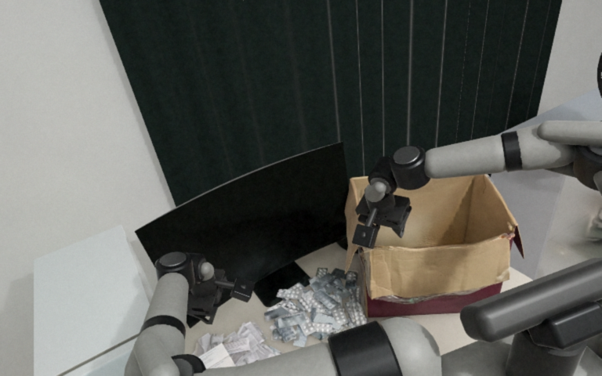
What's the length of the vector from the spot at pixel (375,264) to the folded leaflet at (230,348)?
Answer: 0.462 m
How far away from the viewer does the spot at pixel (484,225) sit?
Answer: 1.100 m
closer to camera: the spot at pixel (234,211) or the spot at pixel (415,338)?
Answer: the spot at pixel (415,338)
